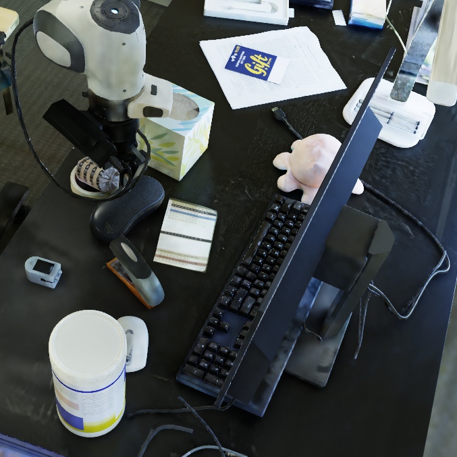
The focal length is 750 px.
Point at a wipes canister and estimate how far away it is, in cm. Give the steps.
Position in the image: (109, 406)
Endpoints: (56, 402), (124, 397)
Apparent size = √((124 − 56)² + (402 − 397)²) = 68 px
True size ≈ 10.1 cm
Distance from the camera = focal length × true size ÷ apparent size = 750 × 10.1 ÷ 68 = 111.4 cm
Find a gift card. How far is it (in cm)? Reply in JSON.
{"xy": [246, 56], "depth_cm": 173.6}
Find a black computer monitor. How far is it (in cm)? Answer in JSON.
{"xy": [350, 265], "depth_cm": 110.8}
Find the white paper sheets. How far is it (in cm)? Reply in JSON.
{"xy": [303, 79], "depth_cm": 170.5}
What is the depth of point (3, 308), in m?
1.29
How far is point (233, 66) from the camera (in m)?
1.71
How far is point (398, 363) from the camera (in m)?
1.29
